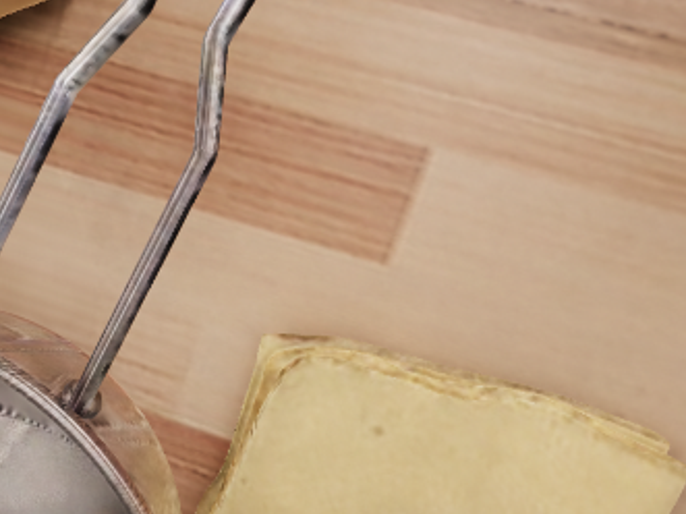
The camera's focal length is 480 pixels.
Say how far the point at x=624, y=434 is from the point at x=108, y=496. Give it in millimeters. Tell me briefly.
From the point at x=624, y=434 to the point at x=108, y=496 it is 128 millimeters.
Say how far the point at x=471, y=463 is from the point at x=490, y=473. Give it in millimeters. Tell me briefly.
From the point at x=471, y=463 to the point at x=490, y=473 it is 5 millimeters.
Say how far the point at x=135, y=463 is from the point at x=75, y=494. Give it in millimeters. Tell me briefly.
From the point at x=135, y=463 to the point at x=75, y=494 it is 31 millimeters.
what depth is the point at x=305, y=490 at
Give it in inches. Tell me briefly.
Seen from the camera, the point at x=305, y=490 lies at a depth of 5.2 inches.
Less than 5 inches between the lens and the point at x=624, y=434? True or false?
False
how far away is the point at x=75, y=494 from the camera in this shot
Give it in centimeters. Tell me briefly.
The camera sees the point at x=75, y=494 at a depth of 8.2 centimeters.
